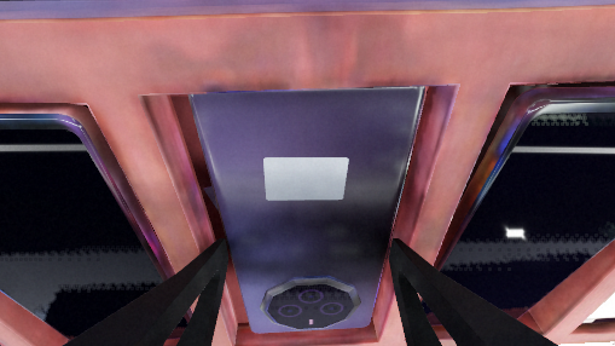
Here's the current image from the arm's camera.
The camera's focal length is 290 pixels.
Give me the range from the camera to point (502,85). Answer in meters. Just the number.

0.085

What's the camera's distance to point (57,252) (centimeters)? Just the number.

11.6

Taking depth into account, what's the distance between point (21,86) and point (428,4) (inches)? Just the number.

4.4

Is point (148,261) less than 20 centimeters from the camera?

yes

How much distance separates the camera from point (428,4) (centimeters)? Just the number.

8.1

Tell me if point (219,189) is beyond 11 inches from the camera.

no

